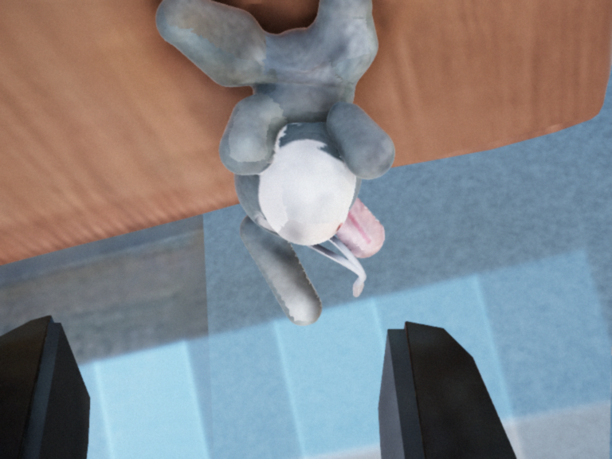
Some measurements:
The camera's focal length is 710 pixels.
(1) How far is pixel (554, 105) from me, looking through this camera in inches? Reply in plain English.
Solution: Its depth is about 8.2 inches.
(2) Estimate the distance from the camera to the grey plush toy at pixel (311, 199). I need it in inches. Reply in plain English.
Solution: It's about 6.2 inches away.
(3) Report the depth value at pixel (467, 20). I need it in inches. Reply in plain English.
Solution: 7.2 inches, roughly.
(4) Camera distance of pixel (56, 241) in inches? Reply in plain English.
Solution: Looks like 9.4 inches.
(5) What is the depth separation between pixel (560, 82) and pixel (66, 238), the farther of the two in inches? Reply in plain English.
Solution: Depth difference is 1.5 inches.
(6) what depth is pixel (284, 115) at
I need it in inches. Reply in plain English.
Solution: The camera is 6.7 inches from pixel (284, 115).
